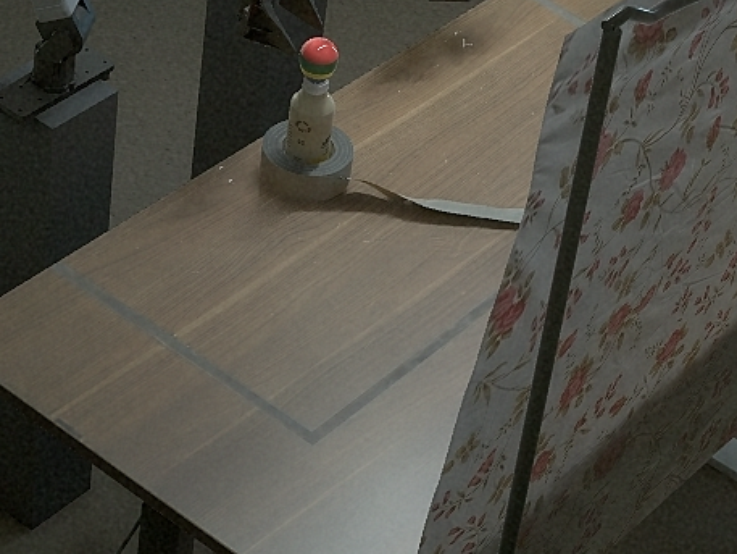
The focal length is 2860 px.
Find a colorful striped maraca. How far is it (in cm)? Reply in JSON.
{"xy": [315, 60], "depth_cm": 410.1}
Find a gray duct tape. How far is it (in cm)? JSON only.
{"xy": [316, 178], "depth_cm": 418.3}
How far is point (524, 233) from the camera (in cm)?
326.9
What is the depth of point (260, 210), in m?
4.18
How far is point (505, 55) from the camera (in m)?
4.56
